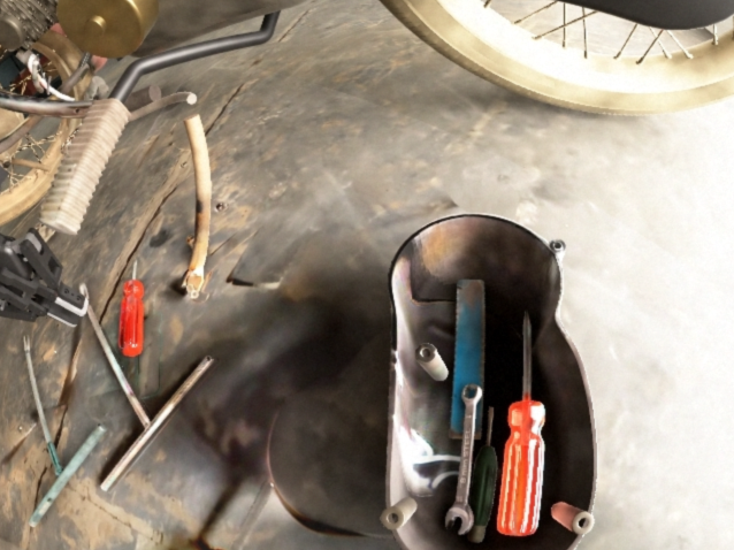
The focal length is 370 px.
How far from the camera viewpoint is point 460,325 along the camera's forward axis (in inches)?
11.37

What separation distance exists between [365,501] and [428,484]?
4.8cm

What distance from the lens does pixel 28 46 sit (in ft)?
0.975

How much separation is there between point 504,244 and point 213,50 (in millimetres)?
343

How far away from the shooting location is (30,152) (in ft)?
3.718

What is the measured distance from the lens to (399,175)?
0.412m

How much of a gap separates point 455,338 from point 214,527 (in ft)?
0.835

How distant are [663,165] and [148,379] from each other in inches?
25.13

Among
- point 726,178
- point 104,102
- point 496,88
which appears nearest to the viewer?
point 104,102

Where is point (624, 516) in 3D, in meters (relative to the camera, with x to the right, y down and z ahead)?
(0.183, 0.172, 0.181)

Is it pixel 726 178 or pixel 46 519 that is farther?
pixel 726 178

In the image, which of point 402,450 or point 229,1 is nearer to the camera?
point 402,450

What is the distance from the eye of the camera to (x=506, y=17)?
25.49 inches

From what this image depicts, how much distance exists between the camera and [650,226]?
301 mm

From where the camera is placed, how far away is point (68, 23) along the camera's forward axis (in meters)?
0.230

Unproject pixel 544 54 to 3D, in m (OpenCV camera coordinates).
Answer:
(0.208, -0.257, 0.347)

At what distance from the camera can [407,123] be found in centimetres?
46.8
